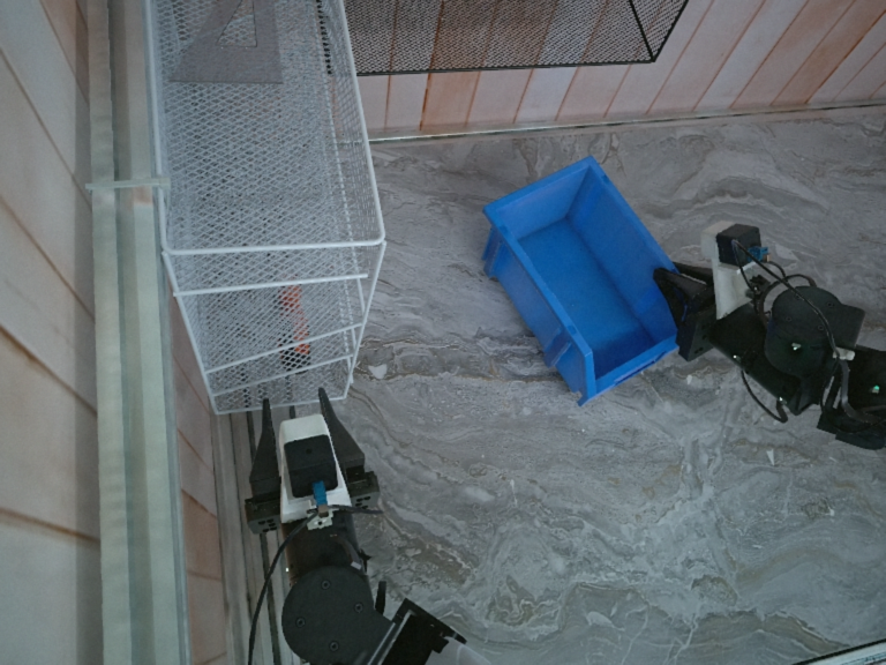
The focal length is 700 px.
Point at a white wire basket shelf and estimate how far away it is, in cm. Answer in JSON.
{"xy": [160, 40], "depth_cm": 47.4}
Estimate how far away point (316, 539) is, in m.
0.521
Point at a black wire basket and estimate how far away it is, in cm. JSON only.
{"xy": [643, 32], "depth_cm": 71.3}
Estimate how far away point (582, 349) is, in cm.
73.0
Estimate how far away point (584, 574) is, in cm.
76.3
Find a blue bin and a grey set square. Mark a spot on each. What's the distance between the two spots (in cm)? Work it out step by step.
Blue bin: at (568, 231), depth ≈ 90.6 cm
Grey set square: at (208, 57), depth ≈ 45.8 cm
Gap in the image plane ≈ 31.9 cm
Depth gap = 90.6 − 45.8 = 44.8 cm
Total distance = √(gap in the image plane² + depth gap²) = √(31.9² + 44.8²) = 55.0 cm
